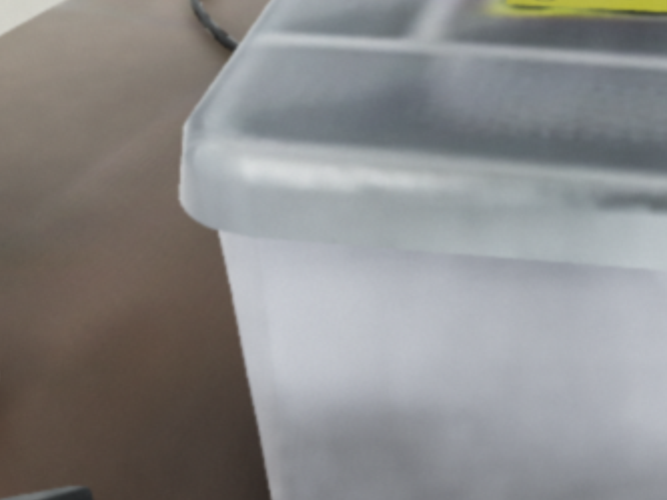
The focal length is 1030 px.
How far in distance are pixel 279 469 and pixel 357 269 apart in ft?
0.149

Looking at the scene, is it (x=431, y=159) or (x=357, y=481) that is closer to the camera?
(x=431, y=159)

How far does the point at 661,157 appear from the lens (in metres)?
0.121

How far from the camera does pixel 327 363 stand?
14.5 centimetres

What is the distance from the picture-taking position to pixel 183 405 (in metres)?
0.213

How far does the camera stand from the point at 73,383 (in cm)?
22.1

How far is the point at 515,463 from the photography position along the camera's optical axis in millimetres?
149

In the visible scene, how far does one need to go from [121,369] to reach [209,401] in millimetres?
23

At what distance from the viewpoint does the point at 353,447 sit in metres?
0.154

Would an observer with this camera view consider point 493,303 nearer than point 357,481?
Yes

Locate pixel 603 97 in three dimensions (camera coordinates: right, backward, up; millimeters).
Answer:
(36, -134, 20)

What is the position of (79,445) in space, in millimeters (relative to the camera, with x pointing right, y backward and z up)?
(-50, -206, -38)

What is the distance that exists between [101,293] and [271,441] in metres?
0.098

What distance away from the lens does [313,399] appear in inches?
5.90

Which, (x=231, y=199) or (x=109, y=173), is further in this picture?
(x=109, y=173)

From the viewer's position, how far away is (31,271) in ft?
0.838

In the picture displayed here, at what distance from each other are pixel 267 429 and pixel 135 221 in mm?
122
